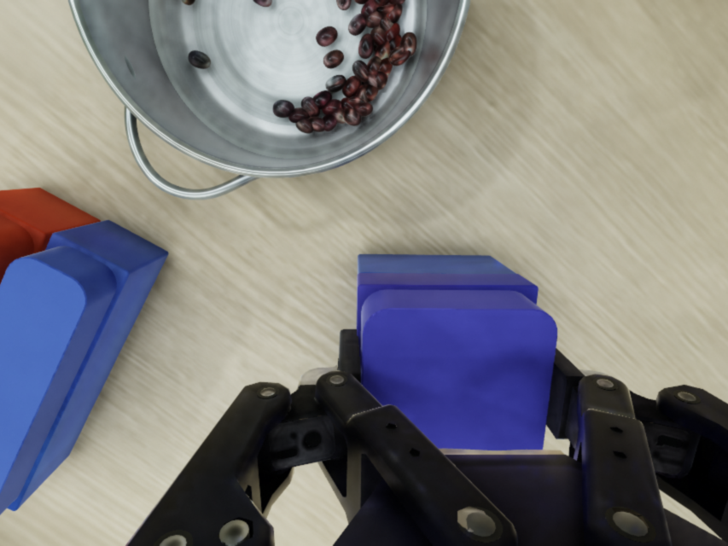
Quick one: depth of the spot at (122, 16) (millimetres)? -> ~151 millimetres
Is the spot at (261, 340) farther from the camera than the spot at (26, 426), or is it the other way around? -> The spot at (261, 340)
Which of the spot at (423, 414) and the spot at (724, 348) is at the greater distance from the camera? -> The spot at (724, 348)
Range to the spot at (452, 132) (millimetres)? -> ~194 millimetres
What's the distance from my viewpoint to the spot at (319, 191) (millimetres)? -> ~199 millimetres
Estimate the real-world distance between the spot at (122, 16) and the spot at (261, 340). [millimetres] -> ~142 millimetres
What distance is there between the spot at (423, 414) and the spot at (724, 348) (millimetres)? -> ~179 millimetres
